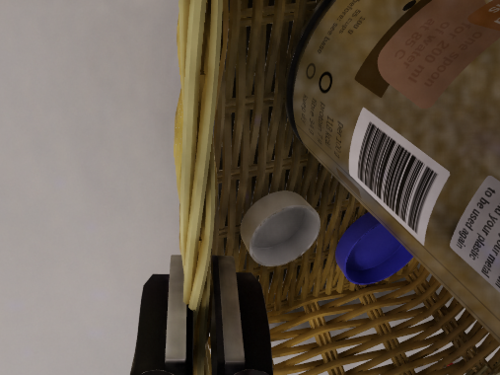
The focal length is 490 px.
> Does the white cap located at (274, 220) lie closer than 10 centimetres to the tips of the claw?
yes
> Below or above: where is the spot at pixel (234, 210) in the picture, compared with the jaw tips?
above
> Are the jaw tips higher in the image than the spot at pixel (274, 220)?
no
